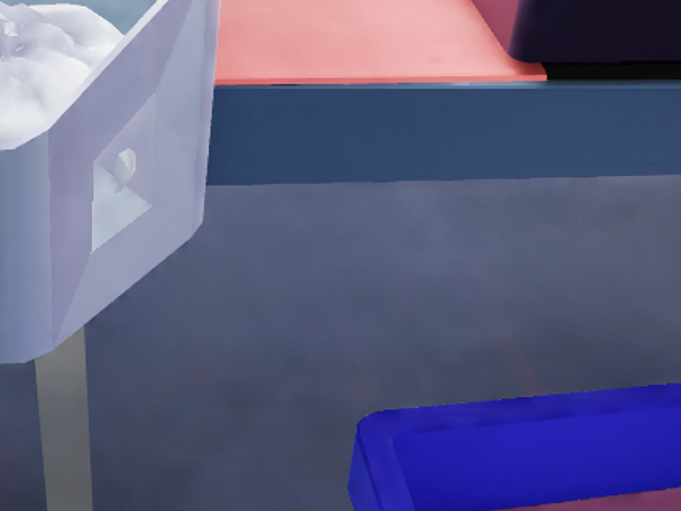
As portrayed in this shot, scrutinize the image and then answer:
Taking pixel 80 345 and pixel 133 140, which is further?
pixel 80 345

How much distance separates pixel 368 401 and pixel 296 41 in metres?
0.951

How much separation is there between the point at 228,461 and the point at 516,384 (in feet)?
1.184

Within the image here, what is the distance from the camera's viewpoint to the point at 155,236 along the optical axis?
1.128 ft

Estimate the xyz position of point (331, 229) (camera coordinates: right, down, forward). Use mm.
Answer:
(-12, -34, 1606)

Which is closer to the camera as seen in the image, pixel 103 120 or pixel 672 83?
pixel 103 120

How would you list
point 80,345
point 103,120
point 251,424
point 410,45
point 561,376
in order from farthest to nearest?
point 561,376 → point 251,424 → point 80,345 → point 410,45 → point 103,120

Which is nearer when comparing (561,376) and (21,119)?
(21,119)

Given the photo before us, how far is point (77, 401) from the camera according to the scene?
102.6cm

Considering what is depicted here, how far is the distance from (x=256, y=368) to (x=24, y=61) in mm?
1084

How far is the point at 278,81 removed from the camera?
16.21 inches

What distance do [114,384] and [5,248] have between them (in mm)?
1068

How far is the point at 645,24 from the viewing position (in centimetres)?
43.0

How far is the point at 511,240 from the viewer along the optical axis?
1.629 m

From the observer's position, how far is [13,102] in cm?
29.7

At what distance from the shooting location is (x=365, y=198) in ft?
5.488

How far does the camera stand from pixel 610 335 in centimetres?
148.7

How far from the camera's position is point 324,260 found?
1550 mm

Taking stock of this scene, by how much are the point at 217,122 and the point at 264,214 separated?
1.205 m

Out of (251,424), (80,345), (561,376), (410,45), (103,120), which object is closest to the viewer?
(103,120)

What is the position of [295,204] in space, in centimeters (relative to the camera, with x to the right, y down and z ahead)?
(-6.1, -6.9, 164.3)

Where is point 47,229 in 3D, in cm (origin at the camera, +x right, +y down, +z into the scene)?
(-7.0, -0.6, 29.1)

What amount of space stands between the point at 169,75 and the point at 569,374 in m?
1.167
